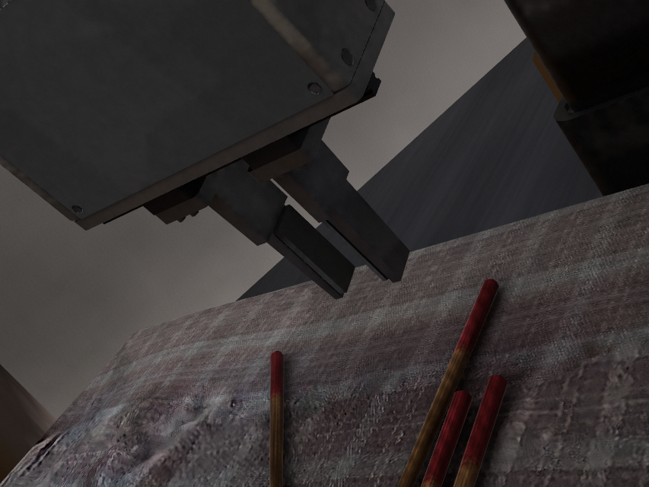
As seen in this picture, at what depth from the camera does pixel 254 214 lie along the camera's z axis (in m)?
0.350

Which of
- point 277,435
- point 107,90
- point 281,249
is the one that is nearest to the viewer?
point 107,90

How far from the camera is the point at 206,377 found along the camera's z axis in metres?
0.540

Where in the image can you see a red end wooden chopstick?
(462, 350)

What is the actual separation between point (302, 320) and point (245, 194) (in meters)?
0.191

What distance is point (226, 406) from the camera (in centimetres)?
50.2

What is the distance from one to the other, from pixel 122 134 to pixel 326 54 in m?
0.088

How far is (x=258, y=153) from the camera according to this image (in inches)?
11.95

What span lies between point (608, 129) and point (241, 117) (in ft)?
1.044

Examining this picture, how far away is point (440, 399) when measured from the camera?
37.2cm

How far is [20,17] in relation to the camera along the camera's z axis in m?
0.283

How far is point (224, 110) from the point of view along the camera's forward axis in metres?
0.288

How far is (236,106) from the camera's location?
0.934ft

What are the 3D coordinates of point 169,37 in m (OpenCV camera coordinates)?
(-0.046, -0.061, 0.271)

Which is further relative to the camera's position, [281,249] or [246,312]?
[246,312]

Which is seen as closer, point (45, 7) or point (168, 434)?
point (45, 7)

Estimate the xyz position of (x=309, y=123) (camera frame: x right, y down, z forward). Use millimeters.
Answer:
(-5, -37, 281)

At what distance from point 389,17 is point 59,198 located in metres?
0.148
